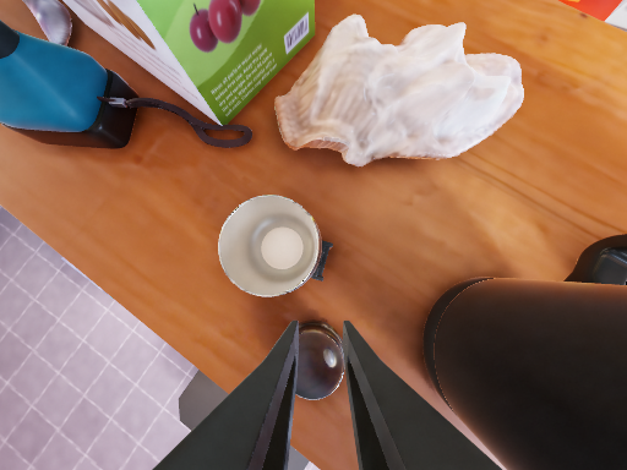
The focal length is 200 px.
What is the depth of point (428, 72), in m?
0.138
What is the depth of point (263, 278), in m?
0.177
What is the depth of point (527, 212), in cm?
20.3
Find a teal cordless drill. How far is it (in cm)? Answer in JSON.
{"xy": [53, 105], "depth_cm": 17.1}
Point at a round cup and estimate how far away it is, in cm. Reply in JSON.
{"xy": [274, 256], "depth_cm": 18.8}
